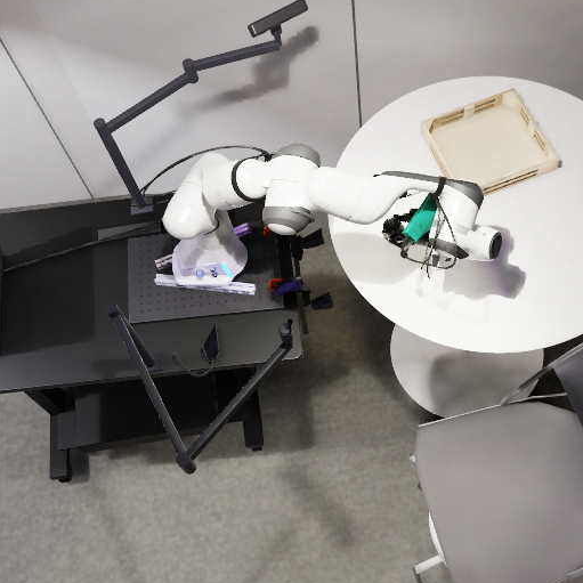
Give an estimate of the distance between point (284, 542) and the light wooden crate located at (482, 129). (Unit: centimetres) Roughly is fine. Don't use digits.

one hundred sixty-two centimetres

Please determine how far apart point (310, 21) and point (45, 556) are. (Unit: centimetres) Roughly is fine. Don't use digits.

two hundred fourteen centimetres

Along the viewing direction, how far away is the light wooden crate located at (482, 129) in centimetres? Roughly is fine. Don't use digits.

two hundred fifty-one centimetres

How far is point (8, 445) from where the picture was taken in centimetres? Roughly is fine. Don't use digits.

three hundred forty centimetres

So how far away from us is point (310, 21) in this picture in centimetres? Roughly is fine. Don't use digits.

two hundred eighty-four centimetres

